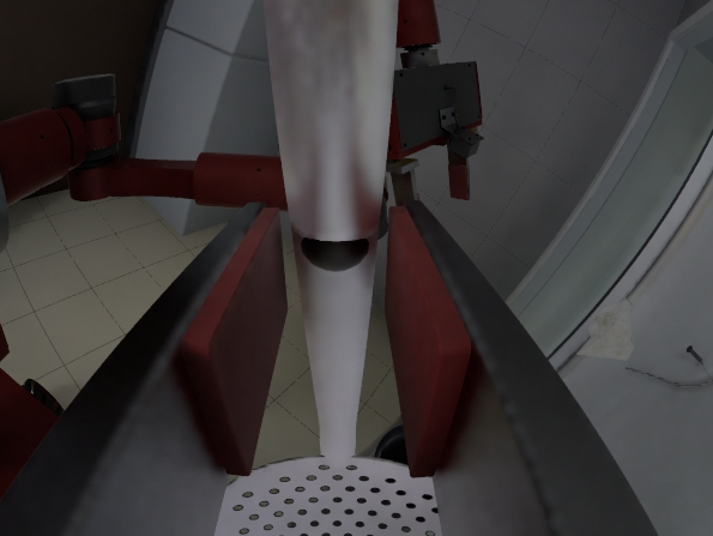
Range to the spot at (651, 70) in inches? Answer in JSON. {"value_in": 43.5}
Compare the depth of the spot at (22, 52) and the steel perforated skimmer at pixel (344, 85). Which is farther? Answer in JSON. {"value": "spot at (22, 52)"}
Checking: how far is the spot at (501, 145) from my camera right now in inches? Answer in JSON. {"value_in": 62.2}
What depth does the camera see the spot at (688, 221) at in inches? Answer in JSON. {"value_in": 20.7}
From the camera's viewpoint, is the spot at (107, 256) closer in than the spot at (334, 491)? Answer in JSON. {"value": false}
